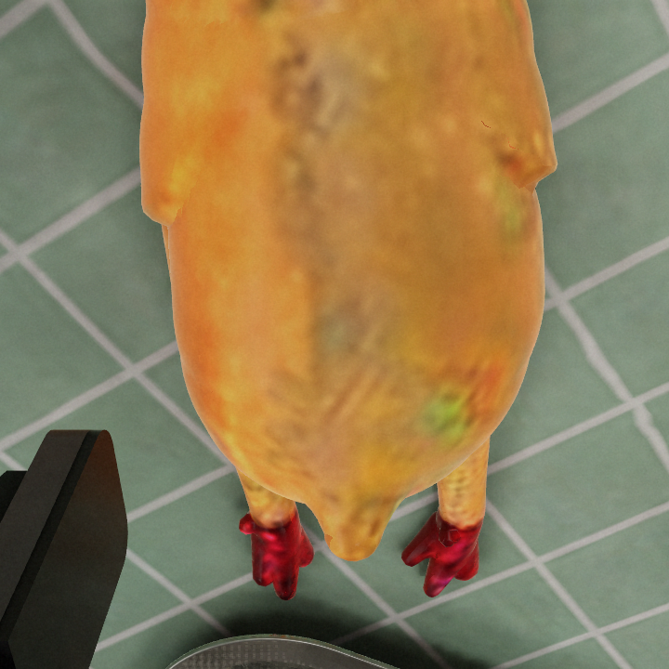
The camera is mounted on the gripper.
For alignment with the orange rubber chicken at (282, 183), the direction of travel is left.
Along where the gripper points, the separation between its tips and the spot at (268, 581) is 3 inches.
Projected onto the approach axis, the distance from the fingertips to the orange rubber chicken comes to 1 inch.
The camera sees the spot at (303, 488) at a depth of 7 inches.
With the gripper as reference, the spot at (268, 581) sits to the left.
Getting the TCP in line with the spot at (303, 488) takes 1 inch left and 1 inch down.
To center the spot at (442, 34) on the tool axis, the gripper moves 0 inches right and 2 inches up.
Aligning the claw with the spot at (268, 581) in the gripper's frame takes 2 inches left and 4 inches down.
